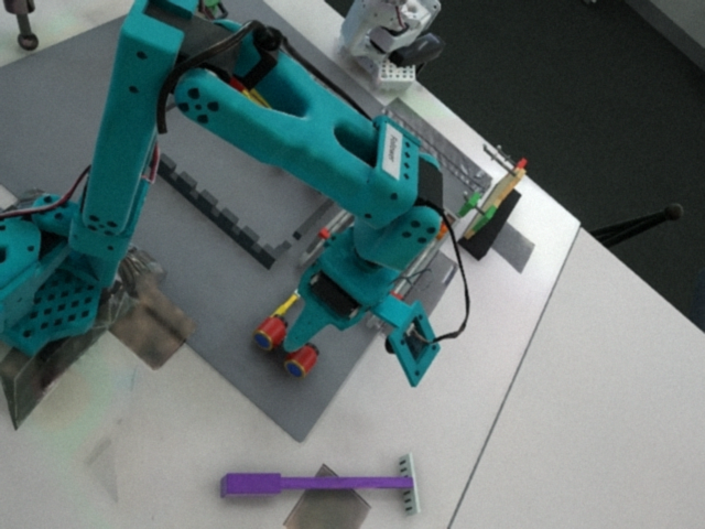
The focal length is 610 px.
the twin red cylinders at pixel column 270, row 338 depth estimate = 0.49 meters
the spot at column 507, row 387 depth estimate = 0.60 meters
the board at pixel column 496, row 202 depth estimate = 0.65 meters
the spot at column 122, row 507 depth estimate = 0.40 meters
the spot at column 358, row 483 depth estimate = 0.47 meters
the spot at column 282, row 420 depth estimate = 0.48 meters
the spot at column 29, row 331 distance from viewpoint = 0.41 meters
